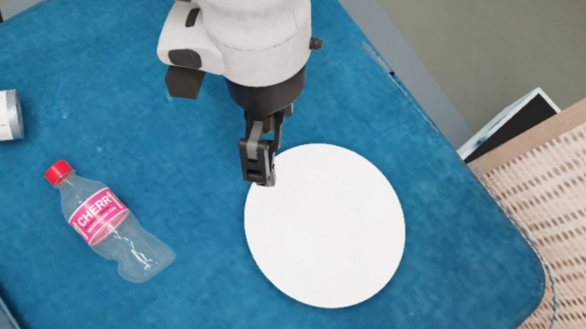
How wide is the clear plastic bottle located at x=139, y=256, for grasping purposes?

0.058 meters

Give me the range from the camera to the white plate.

0.757 meters

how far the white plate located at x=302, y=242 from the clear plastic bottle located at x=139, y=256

0.213 meters

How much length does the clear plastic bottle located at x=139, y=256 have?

0.156 meters

